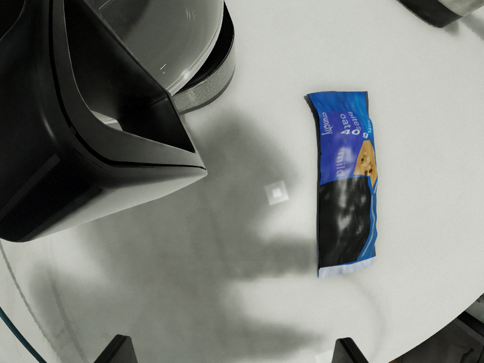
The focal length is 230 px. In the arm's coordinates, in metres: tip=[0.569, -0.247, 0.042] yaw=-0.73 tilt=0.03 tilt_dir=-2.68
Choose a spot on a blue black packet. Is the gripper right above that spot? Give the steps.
Blue black packet: pixel (344, 242)
Going straight down, the gripper lands at: (237, 272)
Error right in the image ≈ 0.079 m
Error up in the image ≈ 0.025 m
Image right, in the arm's axes = (cos(yaw), sin(yaw)) = (cos(-0.73), sin(-0.73)) = (0.745, -0.667)
Image up, in the arm's axes = (-sin(yaw), cos(yaw)) = (0.667, 0.745)
Move = error right × image right + error up × image up = 0.079 × (0.745, -0.667) + 0.025 × (0.667, 0.745) = (0.076, -0.034) m
Goal = tip + move = (0.569, -0.247) + (0.076, -0.034) = (0.645, -0.281) m
Length of the move = √(0.076² + (-0.034)²) = 0.083 m
Lined up (within 0.02 m)? 0.083 ≥ 0.02, so no
